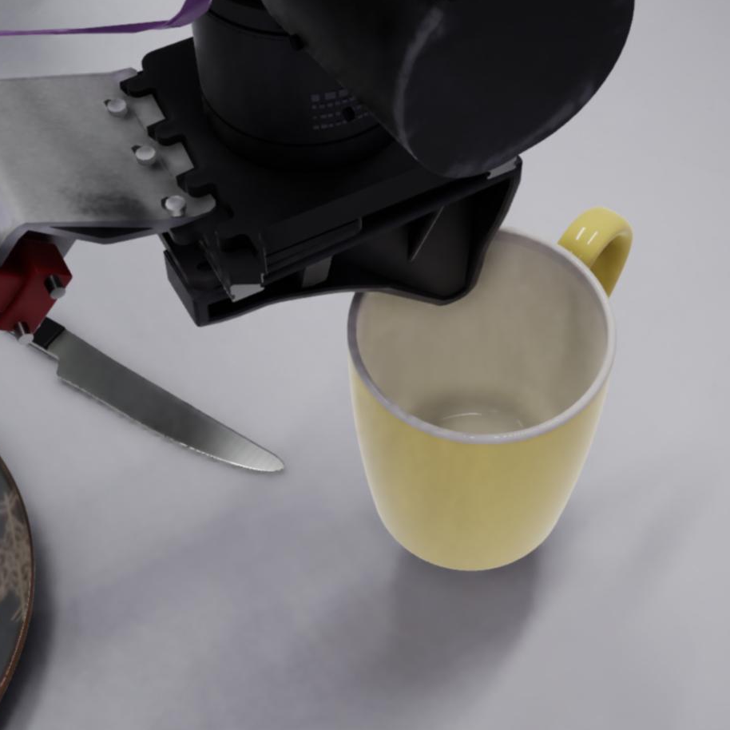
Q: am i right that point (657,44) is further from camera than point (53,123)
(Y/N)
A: Y
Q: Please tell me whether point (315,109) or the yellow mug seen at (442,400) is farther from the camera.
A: the yellow mug seen at (442,400)
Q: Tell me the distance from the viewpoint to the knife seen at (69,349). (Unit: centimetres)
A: 63.2 cm
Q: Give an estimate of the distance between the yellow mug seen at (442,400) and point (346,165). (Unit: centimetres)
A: 17.5 cm
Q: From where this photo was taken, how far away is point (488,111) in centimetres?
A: 30.8 cm
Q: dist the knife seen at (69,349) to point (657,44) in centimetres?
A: 31.6 cm
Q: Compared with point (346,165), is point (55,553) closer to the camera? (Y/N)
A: N
